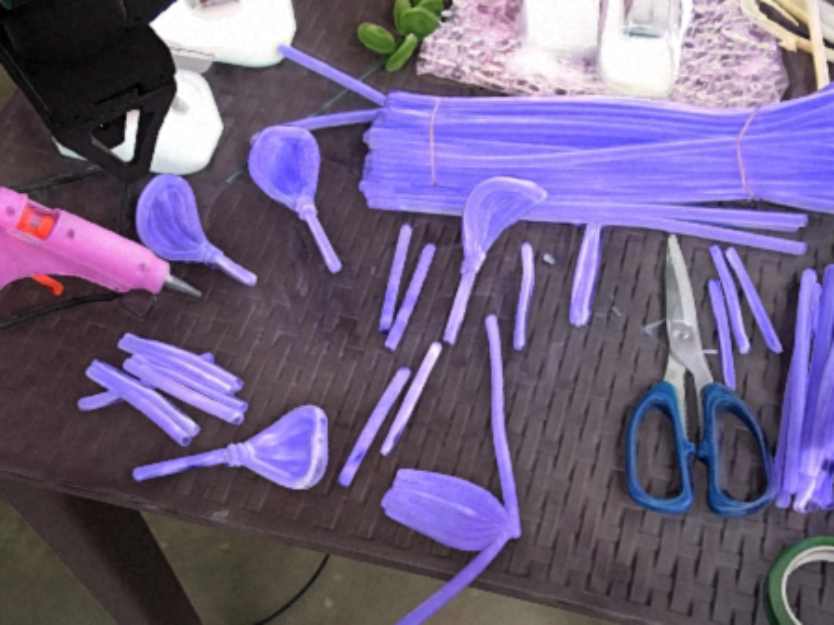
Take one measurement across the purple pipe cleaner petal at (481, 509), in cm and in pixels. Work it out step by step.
Real span ≈ 6.7 cm
Edge pixels: (410, 468), (521, 533)
Apparent span = √((521 - 410)² + (533 - 468)²) = 129 px
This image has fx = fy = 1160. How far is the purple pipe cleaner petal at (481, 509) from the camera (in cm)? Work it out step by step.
Depth = focal length · real span / apparent span = 1160 · 6.7 / 129 = 60.2 cm
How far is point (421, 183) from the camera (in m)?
0.717
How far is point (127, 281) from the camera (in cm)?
64.8
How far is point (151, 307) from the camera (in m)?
0.670
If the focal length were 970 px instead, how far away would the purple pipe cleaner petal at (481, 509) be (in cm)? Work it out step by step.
Depth = focal length · real span / apparent span = 970 · 6.7 / 129 = 50.4 cm
